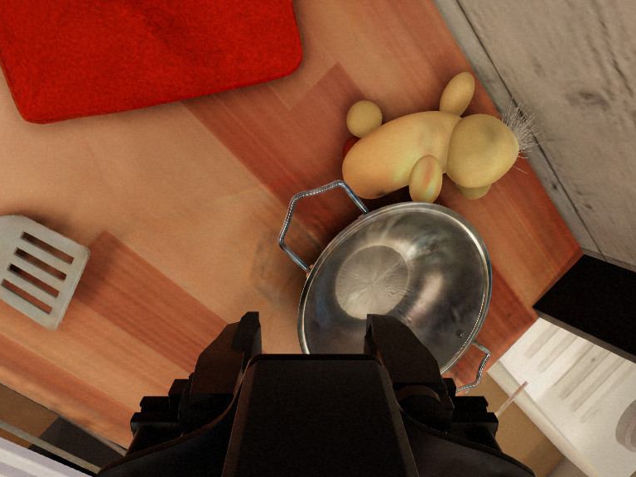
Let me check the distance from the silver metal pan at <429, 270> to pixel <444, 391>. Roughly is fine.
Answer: 11 cm.
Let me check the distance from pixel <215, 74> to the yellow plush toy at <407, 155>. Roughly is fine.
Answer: 8 cm.
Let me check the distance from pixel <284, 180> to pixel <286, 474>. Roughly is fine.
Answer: 14 cm.
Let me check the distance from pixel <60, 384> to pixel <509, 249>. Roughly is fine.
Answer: 23 cm.
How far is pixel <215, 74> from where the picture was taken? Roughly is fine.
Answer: 15 cm.
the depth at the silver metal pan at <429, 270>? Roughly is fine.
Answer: 21 cm.
